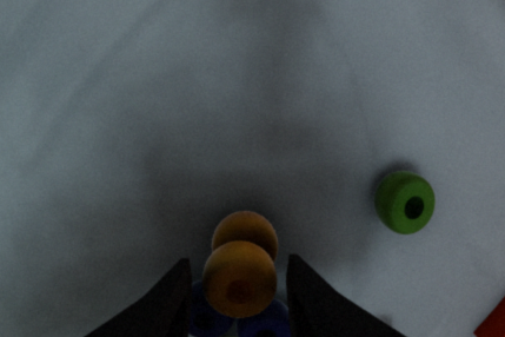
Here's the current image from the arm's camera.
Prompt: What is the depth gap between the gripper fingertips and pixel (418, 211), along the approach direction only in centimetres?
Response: 1.5

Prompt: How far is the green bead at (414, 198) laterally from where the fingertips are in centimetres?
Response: right 8.1

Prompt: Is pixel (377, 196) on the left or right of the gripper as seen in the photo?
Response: right

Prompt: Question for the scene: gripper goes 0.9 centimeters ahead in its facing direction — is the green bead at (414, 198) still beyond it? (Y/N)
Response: Y.

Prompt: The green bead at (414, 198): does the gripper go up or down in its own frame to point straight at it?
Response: up

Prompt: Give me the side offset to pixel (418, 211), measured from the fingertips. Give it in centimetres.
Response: right 8.1

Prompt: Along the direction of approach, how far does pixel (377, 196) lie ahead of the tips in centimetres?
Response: 2.5

